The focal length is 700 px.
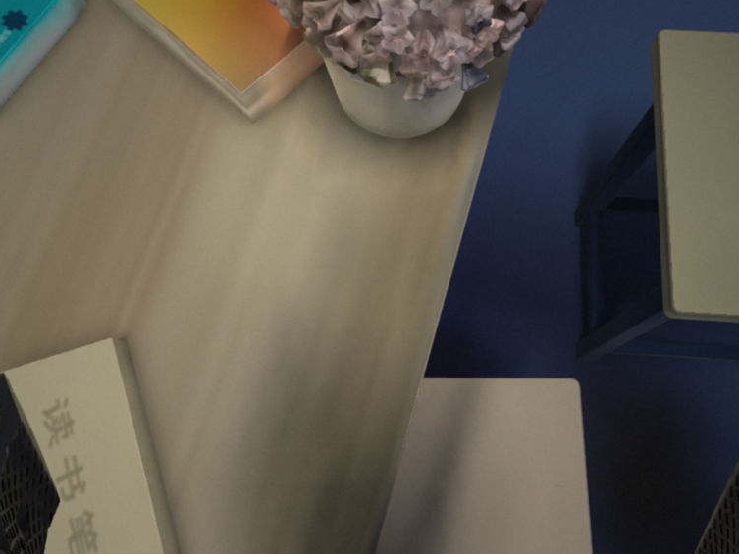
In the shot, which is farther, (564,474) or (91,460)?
(564,474)

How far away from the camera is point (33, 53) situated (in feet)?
1.30

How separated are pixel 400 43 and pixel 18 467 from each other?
199mm

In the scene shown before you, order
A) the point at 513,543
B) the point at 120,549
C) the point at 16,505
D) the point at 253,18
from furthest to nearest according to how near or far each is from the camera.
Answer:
the point at 513,543 → the point at 253,18 → the point at 120,549 → the point at 16,505

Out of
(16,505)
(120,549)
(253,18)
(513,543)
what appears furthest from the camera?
(513,543)

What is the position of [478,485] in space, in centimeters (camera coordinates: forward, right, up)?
(60.3, 9.4, -18.1)

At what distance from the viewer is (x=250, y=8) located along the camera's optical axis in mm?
372

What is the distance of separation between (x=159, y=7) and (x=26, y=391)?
0.21 meters

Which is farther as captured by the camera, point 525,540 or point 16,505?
point 525,540

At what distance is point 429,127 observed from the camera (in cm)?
37.6

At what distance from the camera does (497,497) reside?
600 millimetres

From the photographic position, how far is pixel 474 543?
590 millimetres

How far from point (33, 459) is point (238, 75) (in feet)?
0.93

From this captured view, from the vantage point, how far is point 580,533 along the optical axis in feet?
1.94

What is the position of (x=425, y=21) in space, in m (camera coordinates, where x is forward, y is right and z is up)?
(0.264, 0.021, 0.097)

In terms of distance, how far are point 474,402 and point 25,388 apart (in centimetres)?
39.2

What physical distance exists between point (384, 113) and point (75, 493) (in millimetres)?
233

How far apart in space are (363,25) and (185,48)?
0.453 ft

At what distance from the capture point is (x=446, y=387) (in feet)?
2.06

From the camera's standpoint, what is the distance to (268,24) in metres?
0.37

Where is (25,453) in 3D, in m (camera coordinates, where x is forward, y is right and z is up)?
(0.106, -0.052, -0.027)

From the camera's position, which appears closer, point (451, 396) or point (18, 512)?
point (18, 512)

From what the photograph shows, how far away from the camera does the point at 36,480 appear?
0.360ft
